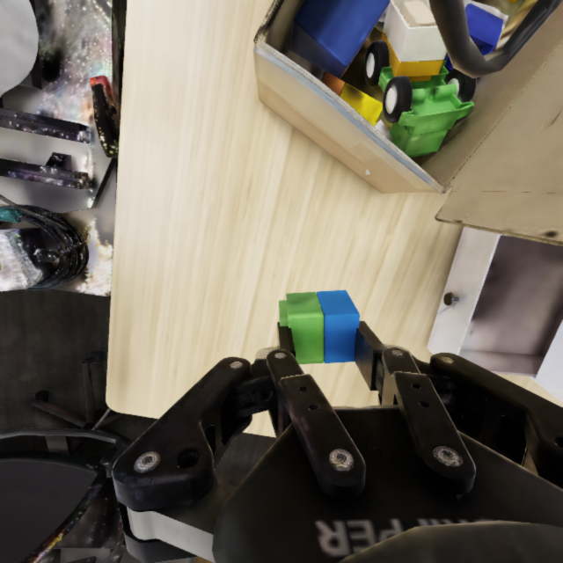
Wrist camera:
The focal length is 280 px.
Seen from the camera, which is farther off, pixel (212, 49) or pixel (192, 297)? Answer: pixel (192, 297)
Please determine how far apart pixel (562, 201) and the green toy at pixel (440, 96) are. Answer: 14.5 cm
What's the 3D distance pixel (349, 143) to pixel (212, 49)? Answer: 15.7 cm
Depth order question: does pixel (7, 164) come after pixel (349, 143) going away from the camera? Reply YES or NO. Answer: YES
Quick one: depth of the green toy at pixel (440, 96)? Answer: 21.1 cm
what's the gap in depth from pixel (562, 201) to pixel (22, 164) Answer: 26.2 cm
